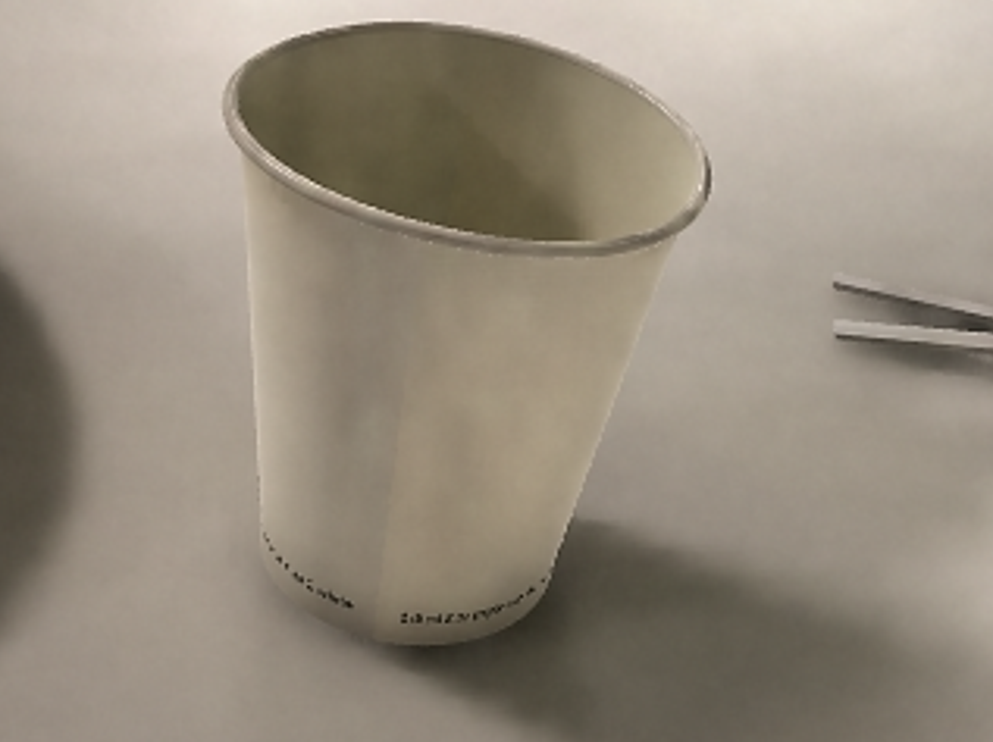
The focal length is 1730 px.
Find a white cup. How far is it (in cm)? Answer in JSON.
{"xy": [446, 176], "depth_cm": 32.3}
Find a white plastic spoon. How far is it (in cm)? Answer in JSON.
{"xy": [931, 305], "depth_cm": 44.8}
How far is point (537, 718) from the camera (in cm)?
30.2
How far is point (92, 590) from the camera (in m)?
0.30
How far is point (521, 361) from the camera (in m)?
0.27
